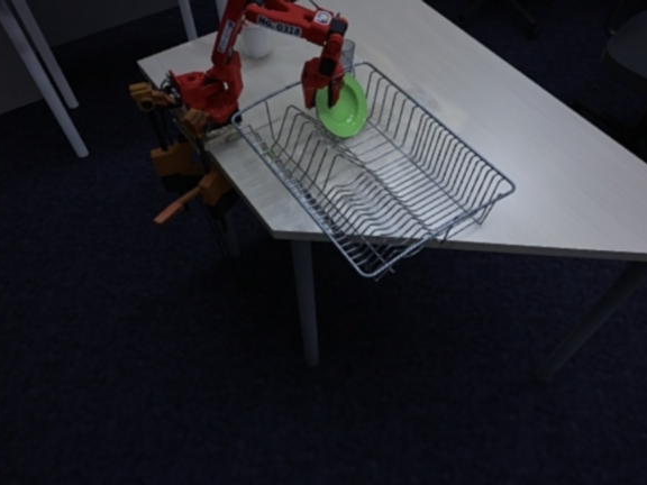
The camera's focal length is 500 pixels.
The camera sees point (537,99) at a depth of 1058 millimetres.
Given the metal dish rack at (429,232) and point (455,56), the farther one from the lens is point (455,56).
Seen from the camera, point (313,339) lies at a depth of 1337 millimetres.
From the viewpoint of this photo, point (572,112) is 1031 millimetres away.
